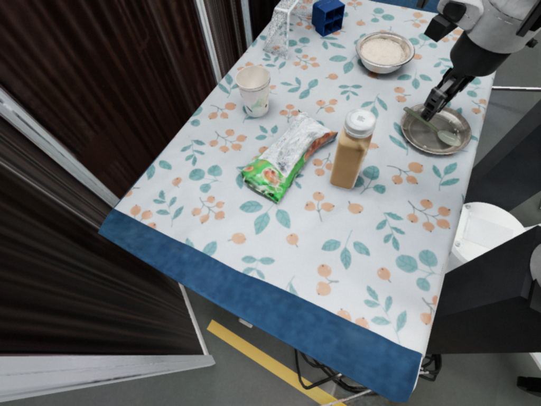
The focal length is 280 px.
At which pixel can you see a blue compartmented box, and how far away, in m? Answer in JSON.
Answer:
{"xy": [328, 18], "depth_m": 0.760}

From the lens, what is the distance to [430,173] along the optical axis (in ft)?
1.805

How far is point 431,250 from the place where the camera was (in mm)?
479

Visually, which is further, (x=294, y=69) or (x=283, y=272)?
(x=294, y=69)

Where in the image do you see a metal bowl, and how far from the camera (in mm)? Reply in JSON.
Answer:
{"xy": [372, 66], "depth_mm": 675}

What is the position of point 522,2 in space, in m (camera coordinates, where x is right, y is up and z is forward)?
(0.304, 0.242, 0.342)

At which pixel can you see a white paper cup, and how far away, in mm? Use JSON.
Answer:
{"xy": [254, 107], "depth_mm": 616}

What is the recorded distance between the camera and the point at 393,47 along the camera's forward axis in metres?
0.700

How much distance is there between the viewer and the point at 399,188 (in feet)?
1.765

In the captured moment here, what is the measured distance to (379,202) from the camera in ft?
1.723

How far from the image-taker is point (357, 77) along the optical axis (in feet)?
2.268

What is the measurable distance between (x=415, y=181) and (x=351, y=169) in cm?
15.1

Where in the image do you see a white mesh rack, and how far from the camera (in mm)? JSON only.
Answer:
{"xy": [286, 11], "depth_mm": 634}

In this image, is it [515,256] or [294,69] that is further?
[294,69]

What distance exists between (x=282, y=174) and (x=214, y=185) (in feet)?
0.451

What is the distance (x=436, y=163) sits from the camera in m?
0.560

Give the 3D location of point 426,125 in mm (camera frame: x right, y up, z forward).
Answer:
(333, 165, 605)

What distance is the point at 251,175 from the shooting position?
547mm

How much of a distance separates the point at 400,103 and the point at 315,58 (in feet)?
0.818

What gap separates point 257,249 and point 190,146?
280 millimetres

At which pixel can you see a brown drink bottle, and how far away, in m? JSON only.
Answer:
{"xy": [342, 168], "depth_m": 0.492}
